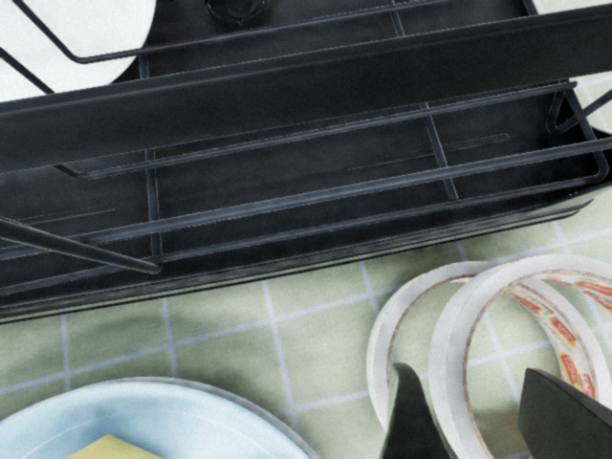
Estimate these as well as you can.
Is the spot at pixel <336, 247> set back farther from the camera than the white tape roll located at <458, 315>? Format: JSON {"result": true}
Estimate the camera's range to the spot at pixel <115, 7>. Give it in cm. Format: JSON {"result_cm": 15.3}
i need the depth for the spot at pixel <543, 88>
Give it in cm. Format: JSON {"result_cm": 14.4}
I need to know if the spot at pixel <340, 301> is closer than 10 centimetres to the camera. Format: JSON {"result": false}
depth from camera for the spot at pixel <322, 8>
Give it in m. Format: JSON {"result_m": 0.190}
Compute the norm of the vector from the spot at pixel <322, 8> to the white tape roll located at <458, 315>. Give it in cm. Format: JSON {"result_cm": 17.3}
